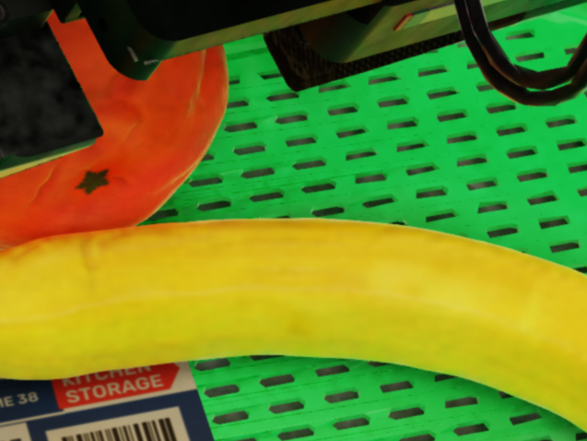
The depth of the yellow banana near column 179, row 274 is 0.53 meters.
The camera is separated from the spot at column 559, row 197 by 0.60 meters.
The distance between the lens and the spot at column 349, row 151 is 0.60 meters.
